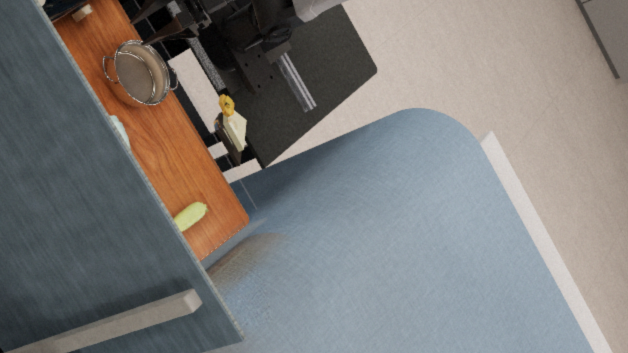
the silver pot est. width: 0.10 m
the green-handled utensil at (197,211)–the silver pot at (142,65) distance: 0.23 m
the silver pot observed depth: 1.52 m
